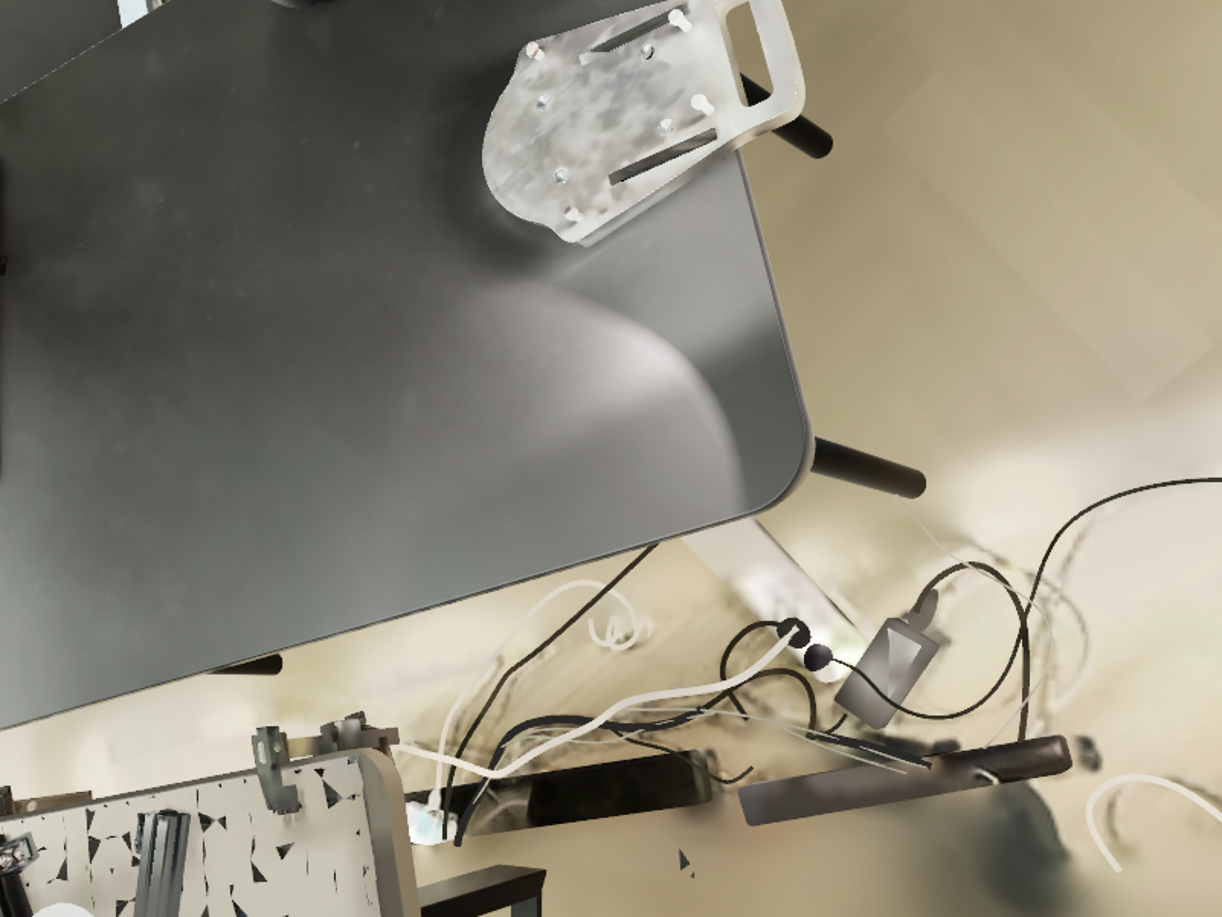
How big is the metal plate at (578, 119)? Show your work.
True span ≈ 28.6 cm
Edges: (489, 187), (782, 6)
Apparent span = √((782 − 489)² + (187 − 6)²) = 344 px
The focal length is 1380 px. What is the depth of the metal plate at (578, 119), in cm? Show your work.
Distance = focal length × true span ÷ apparent span = 1380 × 28.6 ÷ 344 = 114.7 cm
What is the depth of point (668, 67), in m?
1.121
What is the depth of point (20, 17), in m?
1.813
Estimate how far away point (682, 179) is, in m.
1.115
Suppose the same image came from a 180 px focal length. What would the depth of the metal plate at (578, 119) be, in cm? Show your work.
Distance = focal length × true span ÷ apparent span = 180 × 28.6 ÷ 344 = 15.0 cm
